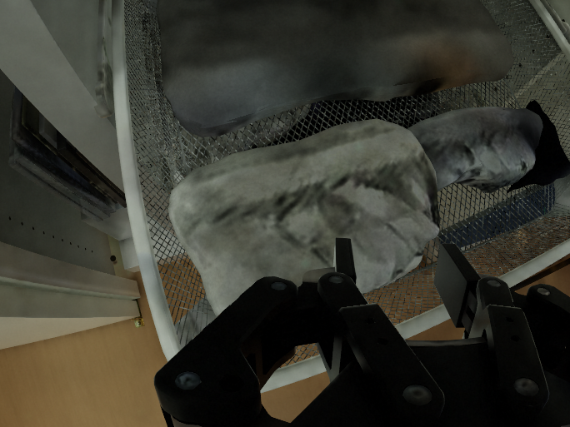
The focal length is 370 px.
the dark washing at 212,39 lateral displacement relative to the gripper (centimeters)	left by 13.4
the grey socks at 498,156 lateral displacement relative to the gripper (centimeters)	right by 12.4
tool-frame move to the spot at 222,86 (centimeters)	left by 11.9, up by 8.4 and forward by 15.4
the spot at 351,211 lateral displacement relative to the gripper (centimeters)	left by 1.5
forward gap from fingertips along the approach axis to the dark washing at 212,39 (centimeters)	17.2
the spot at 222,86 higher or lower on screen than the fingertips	higher
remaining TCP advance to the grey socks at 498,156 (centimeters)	15.5
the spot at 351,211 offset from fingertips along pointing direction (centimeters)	8.7
